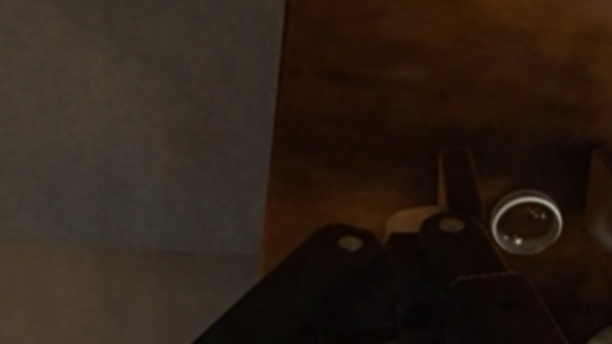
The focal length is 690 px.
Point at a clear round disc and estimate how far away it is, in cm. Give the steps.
Location: (515, 230)
Endpoints: (490, 222), (561, 222)
Apparent span = 561 - 490 = 71 px
Physical span: about 1.8 cm
Distance from the camera = focal length * physical span / apparent span = 690 * 1.8 / 71 = 17.5 cm
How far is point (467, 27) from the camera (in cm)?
16.0
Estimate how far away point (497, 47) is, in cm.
16.2
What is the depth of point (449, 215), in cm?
12.8
